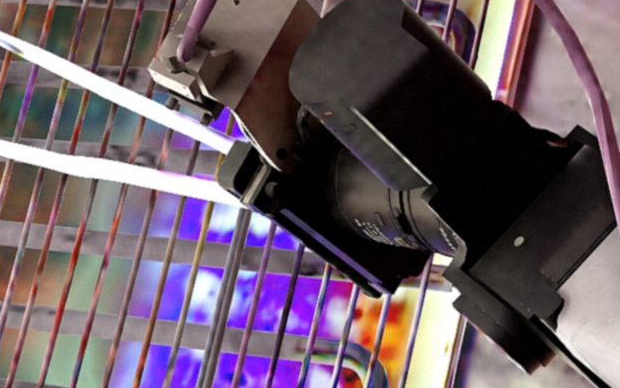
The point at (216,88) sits 4 feet from the camera.
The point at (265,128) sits 4 feet from the camera.
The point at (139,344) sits 5 feet from the camera.
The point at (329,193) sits 4 feet from the camera.
